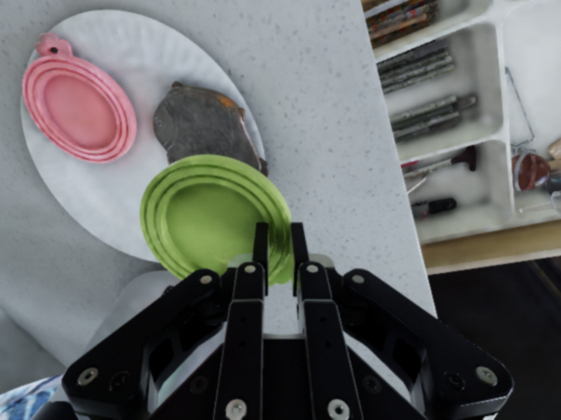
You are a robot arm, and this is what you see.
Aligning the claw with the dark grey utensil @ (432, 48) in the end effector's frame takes 16.5 cm to the right and 10.2 cm up.
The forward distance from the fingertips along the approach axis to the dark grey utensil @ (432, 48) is 20.0 cm.
